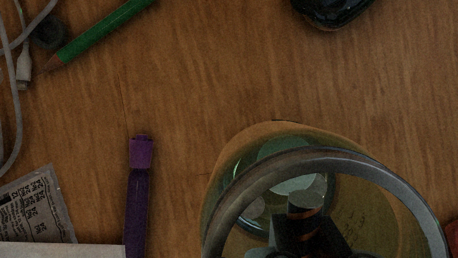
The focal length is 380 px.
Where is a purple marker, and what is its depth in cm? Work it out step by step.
Position in the image: (135, 219)
Edges: (124, 212), (147, 213)
Apparent span = sqrt((147 - 124)^2 + (213 - 212)^2) = 23 px
Real span ≈ 1.7 cm
Depth = focal length * real span / apparent span = 380 * 1.7 / 23 = 28.1 cm
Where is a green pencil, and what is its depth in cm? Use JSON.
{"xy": [60, 54], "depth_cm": 28.2}
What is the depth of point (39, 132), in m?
0.298
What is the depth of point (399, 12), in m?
0.287
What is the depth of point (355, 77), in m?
0.291
